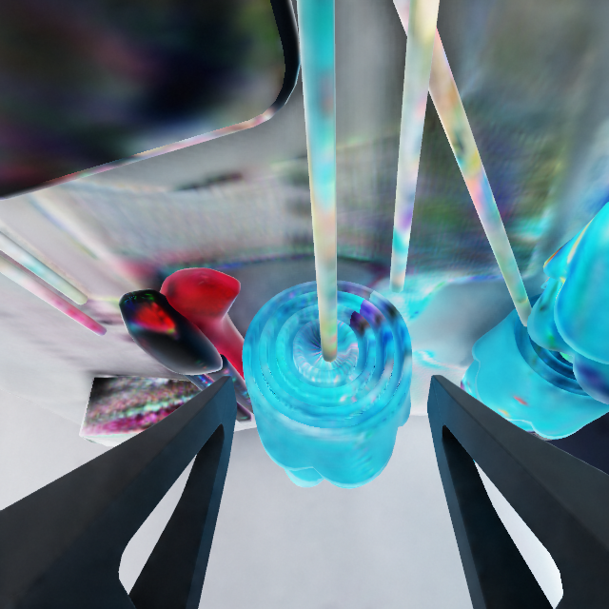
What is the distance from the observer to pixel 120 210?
89 millimetres

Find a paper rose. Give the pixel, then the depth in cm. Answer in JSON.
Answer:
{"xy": [298, 384], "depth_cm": 9.0}

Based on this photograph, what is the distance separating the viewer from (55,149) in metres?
0.062

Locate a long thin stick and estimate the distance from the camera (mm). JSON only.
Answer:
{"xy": [413, 88], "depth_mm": 59}

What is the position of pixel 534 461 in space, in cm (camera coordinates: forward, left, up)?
(6.2, -3.9, -2.7)

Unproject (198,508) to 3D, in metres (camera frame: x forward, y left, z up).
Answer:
(0.092, 0.027, -0.052)

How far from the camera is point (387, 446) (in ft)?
0.337

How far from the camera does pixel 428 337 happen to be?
0.162 m

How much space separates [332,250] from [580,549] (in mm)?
56

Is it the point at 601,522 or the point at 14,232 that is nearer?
the point at 601,522

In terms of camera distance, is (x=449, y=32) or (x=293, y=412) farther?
(x=293, y=412)

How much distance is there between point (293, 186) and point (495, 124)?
0.150 feet

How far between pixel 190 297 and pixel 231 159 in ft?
0.122

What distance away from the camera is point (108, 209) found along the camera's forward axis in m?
0.088

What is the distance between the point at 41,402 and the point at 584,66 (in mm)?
248

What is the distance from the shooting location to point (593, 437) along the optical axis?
0.208 m

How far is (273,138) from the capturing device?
76mm

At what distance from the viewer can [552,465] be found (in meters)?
0.060

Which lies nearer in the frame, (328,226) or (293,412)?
(328,226)
